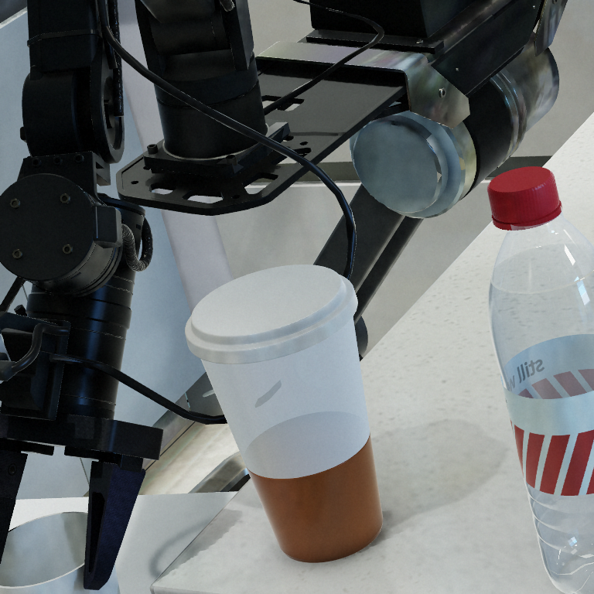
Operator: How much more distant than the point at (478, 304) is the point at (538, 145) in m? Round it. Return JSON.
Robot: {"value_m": 1.3}
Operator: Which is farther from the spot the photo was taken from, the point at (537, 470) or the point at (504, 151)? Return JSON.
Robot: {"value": "point at (504, 151)"}
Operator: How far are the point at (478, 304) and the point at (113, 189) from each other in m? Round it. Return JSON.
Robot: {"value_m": 1.6}
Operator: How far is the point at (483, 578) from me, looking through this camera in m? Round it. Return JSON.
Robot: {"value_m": 1.0}
